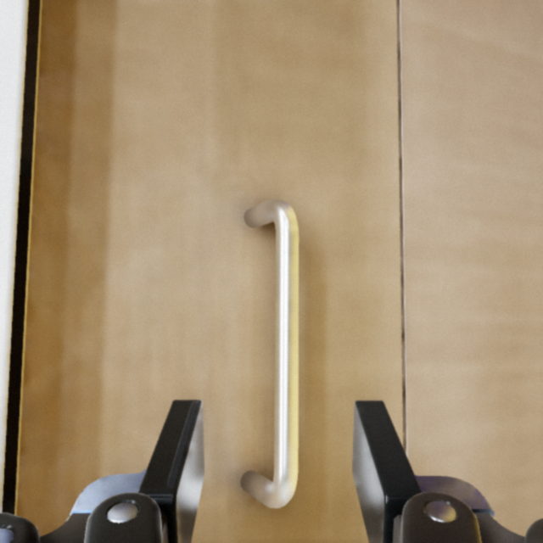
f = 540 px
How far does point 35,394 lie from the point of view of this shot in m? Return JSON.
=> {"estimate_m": 0.175}
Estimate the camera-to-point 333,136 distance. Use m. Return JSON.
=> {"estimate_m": 0.236}
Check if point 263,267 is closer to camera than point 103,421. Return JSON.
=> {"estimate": false}
